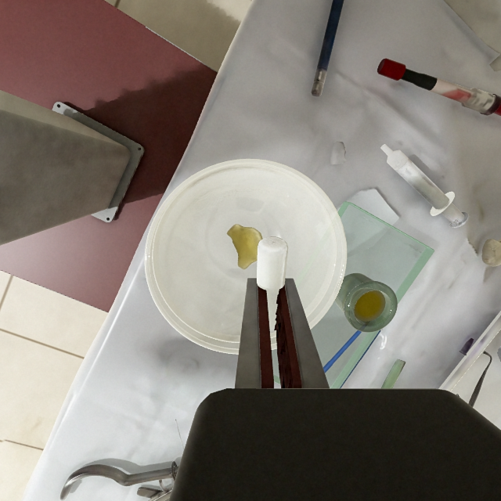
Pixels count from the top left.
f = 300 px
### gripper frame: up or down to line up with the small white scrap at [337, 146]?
up

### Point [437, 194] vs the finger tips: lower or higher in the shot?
Higher

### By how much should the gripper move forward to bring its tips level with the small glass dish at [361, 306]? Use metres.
0.075

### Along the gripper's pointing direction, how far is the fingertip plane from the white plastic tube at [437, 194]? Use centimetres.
12.1

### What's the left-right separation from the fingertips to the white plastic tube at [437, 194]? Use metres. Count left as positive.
-0.127

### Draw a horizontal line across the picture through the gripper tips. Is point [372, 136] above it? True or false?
True

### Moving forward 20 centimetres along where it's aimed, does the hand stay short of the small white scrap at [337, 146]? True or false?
False

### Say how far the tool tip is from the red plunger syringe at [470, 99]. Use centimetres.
20.9

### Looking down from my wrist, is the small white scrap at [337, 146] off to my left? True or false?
False

